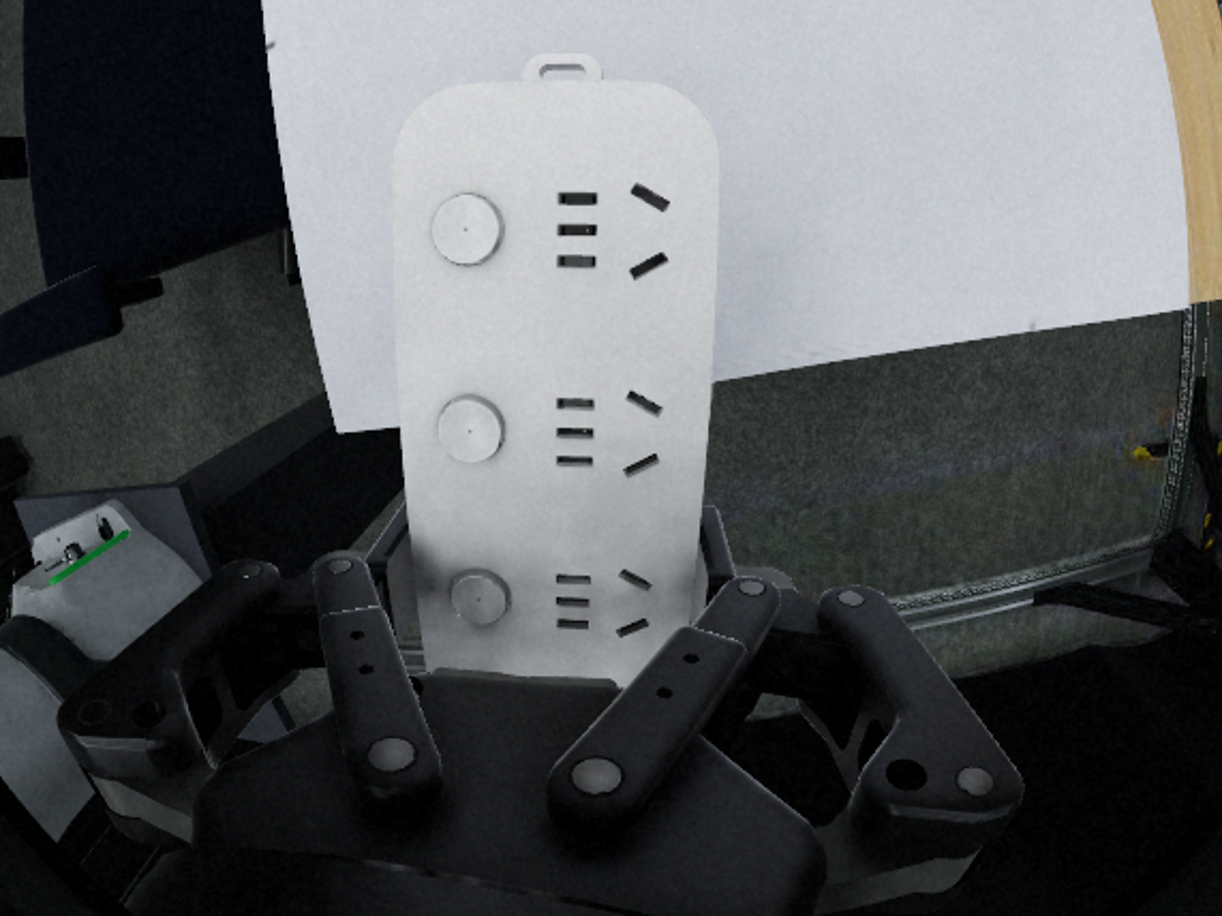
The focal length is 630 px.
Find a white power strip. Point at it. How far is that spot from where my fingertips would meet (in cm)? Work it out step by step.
Where the fingertips would meet: pixel (561, 526), depth ≈ 16.8 cm
White power strip: pixel (521, 570), depth ≈ 14.1 cm
Forward = object depth - fingertip depth = 14.1 - 16.8 = -2.7 cm
Right of the fingertips ≈ -0.9 cm
Down from the fingertips ≈ 0.5 cm
Straight-line distance = √(forward² + right² + down²) = √((-2.7)² + (-0.9)² + 0.5²) = 2.9 cm
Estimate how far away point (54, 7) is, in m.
0.49
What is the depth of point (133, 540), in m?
0.35
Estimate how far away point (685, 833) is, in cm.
6.2
